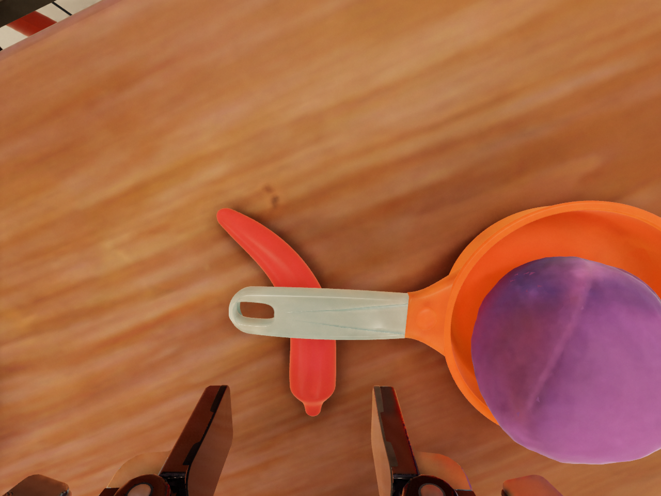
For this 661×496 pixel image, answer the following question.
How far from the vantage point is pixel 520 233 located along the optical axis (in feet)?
0.488

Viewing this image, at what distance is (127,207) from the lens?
0.152 meters

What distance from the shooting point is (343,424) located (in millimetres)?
173

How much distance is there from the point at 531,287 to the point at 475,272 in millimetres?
38

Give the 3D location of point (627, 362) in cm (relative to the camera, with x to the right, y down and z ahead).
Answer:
(7.8, 3.0, 9.8)

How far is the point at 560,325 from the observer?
0.103 metres

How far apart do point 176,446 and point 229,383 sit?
0.078m

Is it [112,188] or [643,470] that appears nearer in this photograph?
[112,188]

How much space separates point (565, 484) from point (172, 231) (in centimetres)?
21.8

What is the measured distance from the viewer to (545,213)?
0.401 feet

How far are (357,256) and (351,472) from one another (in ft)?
0.351

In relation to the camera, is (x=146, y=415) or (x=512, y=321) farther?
(x=146, y=415)

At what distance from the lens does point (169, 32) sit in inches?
5.45

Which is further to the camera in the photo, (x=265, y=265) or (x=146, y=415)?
(x=146, y=415)

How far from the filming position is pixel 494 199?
5.95 inches

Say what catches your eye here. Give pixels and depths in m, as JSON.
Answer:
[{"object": "purple rounded toy", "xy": [552, 400], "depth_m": 0.105}, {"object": "red toy chili", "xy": [289, 268], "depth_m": 0.141}]

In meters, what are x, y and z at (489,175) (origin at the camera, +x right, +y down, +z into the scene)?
(0.064, -0.029, 0.149)

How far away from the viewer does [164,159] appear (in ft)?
0.486
